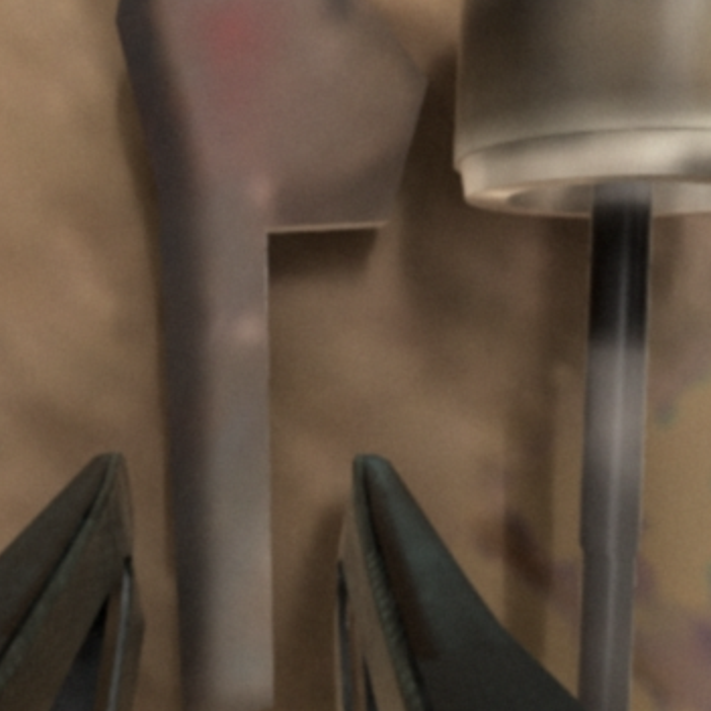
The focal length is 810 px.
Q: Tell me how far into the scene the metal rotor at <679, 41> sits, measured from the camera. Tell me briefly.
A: Close to 7.6 centimeters.
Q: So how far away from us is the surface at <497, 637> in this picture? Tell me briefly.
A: 6.6 centimeters, roughly.
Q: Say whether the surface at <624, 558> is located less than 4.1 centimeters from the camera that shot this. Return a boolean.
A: false
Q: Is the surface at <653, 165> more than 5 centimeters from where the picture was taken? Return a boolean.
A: true
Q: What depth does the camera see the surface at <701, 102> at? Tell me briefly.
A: Looks like 7.6 centimeters.
